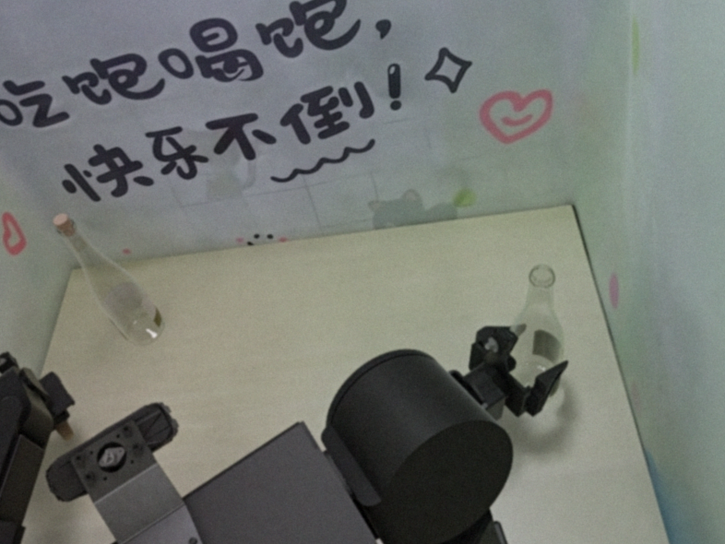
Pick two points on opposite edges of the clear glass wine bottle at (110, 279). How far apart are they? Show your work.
Real span ≈ 6.4 cm
Edges: (92, 294), (124, 270)
Span in the image = √((124 - 92)² + (294 - 270)²) = 40 px
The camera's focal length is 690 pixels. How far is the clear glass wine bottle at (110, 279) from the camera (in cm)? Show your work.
Depth = focal length × real span / span in the image = 690 × 6.4 / 40 = 110.4 cm
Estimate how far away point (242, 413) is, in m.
1.138
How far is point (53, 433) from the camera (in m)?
1.176
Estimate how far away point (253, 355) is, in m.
1.205
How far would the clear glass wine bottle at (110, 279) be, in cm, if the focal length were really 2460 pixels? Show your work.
Depth = focal length × real span / span in the image = 2460 × 6.4 / 40 = 393.6 cm
